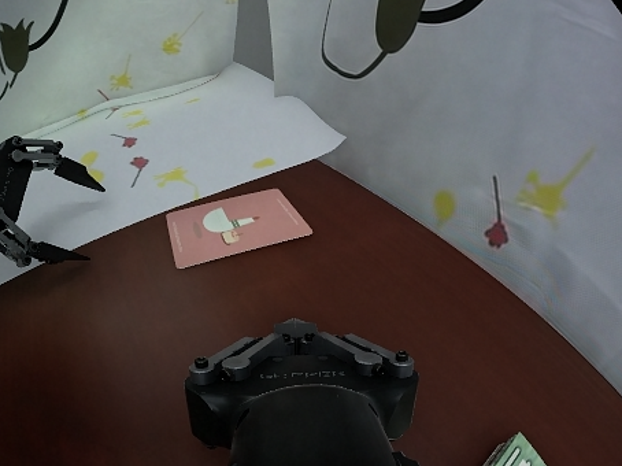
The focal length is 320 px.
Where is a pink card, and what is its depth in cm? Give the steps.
Pixel: (271, 211)
Edges: (171, 241), (294, 209)
Apparent span = sqrt((294 - 171)^2 + (241 - 209)^2) = 127 px
Real span ≈ 13.2 cm
Depth = focal length * real span / apparent span = 320 * 13.2 / 127 = 33.3 cm
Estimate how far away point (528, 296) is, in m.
0.242
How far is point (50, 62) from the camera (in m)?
0.370
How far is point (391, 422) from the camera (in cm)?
10.3
